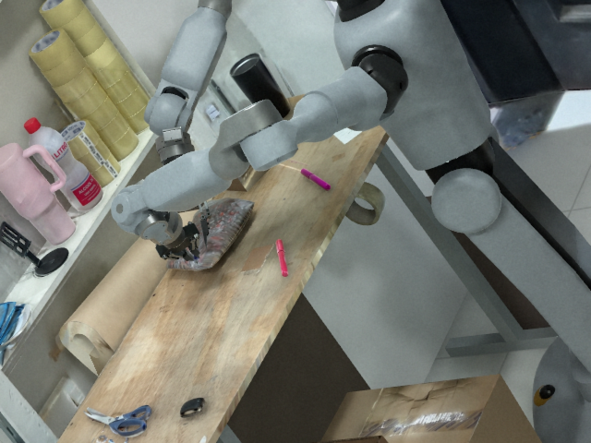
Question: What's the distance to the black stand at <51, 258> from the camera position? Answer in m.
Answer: 3.76 m

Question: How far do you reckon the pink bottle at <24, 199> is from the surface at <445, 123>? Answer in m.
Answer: 0.95 m

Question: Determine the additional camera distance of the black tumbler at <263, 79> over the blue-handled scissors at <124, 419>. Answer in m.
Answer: 0.65 m

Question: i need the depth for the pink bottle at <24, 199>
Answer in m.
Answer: 3.72 m

